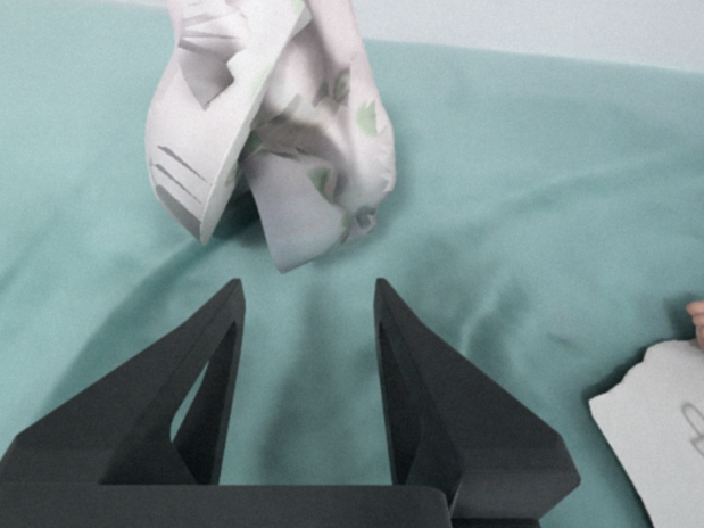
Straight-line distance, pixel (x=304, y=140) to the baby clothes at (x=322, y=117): 1.2 cm.
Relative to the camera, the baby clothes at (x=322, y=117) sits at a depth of 15.5 cm.
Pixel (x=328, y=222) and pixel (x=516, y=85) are 25.1 cm apart.
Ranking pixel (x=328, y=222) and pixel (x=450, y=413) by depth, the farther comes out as pixel (x=328, y=222).
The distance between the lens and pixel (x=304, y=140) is 16.0 cm.
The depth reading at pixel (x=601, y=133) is 28.7 cm.
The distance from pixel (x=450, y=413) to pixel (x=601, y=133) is 30.1 cm.
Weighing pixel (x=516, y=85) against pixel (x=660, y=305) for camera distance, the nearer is pixel (x=660, y=305).
